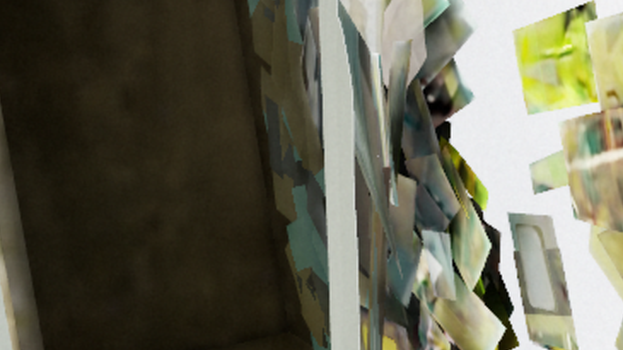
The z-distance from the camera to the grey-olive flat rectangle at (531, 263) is 27.3 cm.
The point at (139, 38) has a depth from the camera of 56.6 cm.
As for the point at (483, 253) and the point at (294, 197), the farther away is the point at (294, 197).
